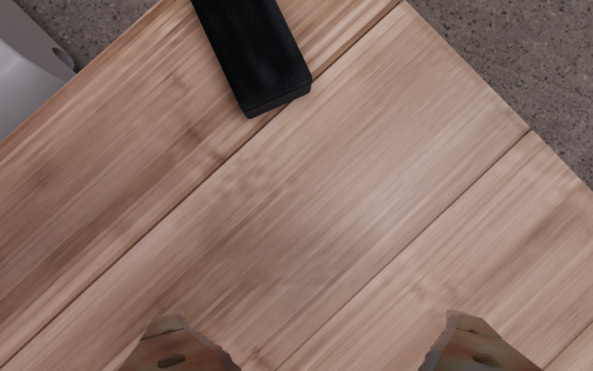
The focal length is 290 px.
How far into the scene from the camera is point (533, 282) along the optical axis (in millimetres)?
243

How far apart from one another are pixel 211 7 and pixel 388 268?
0.252 metres

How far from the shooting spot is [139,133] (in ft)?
0.810

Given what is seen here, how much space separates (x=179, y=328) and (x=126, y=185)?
0.596ft

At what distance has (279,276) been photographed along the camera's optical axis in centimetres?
24.3

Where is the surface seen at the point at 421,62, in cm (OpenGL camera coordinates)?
(10.7, 10.5, -24.9)

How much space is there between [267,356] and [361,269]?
0.347 feet

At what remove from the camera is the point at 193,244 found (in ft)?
0.800

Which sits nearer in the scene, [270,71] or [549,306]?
[270,71]

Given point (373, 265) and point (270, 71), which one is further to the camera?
point (373, 265)

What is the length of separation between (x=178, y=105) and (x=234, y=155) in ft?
0.211

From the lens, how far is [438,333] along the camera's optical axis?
0.242 meters

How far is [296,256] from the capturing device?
244 millimetres

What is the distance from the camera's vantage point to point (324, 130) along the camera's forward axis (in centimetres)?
24.7

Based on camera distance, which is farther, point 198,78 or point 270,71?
point 198,78

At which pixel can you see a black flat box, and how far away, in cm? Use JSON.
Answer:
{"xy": [245, 26], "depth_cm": 22.2}

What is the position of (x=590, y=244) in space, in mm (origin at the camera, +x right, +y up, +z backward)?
(249, -50, -244)

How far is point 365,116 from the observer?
0.812 feet
